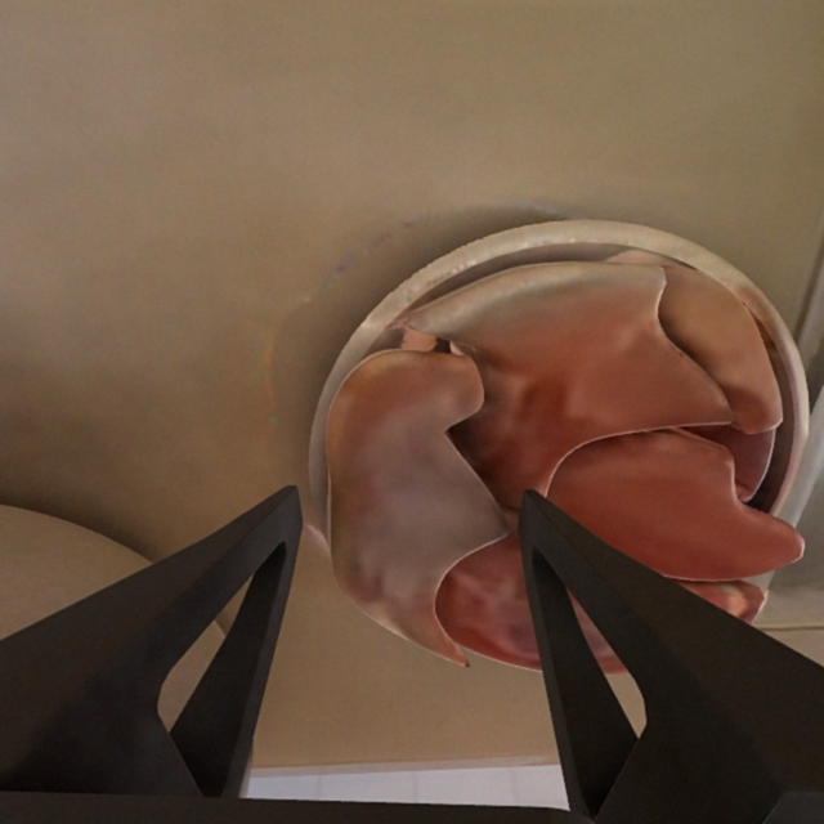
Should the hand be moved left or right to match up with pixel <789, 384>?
right
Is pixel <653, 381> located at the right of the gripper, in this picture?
Yes
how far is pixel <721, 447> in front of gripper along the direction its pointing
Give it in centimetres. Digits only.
1.0
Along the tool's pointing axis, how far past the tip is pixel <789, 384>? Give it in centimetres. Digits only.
2.0
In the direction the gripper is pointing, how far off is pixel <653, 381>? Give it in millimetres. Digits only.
10
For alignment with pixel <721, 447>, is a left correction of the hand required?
No
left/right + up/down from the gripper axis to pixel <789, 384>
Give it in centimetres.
right: 10.5, then up: 2.8
